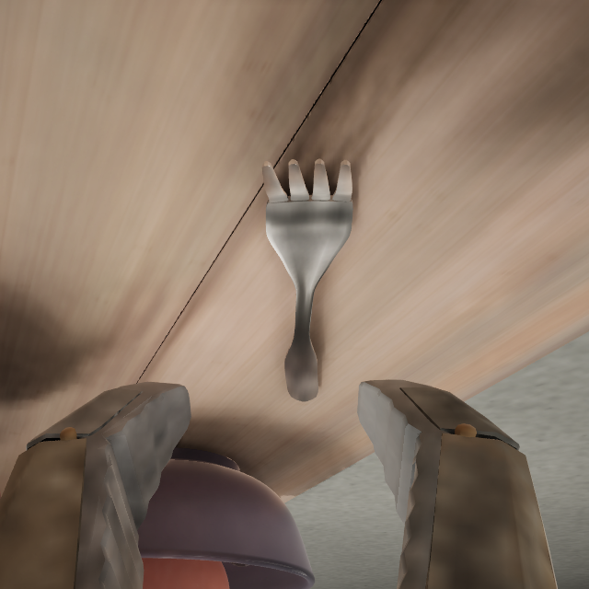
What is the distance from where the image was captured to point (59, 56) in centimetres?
14.6

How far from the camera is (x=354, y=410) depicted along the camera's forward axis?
0.323m

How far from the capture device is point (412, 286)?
8.93 inches

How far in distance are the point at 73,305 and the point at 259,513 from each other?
6.17 inches

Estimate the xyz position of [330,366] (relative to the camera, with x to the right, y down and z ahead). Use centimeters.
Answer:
(1.5, 3.1, 28.1)

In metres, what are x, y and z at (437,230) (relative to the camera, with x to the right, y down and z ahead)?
(0.043, -0.019, 0.200)

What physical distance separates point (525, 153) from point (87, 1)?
4.39 inches

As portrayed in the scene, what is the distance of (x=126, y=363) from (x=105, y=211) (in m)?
0.103

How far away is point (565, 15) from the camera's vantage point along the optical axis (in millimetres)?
137

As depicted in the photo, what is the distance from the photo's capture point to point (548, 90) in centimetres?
15.4

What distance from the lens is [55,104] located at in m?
0.158

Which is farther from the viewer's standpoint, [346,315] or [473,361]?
[473,361]

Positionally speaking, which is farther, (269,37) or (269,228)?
(269,228)

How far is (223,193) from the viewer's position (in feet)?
0.609

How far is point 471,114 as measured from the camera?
0.527 feet

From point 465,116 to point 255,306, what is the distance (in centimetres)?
10.7

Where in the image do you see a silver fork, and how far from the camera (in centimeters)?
(291, 220), 19.1 centimeters

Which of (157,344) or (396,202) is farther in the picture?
(157,344)
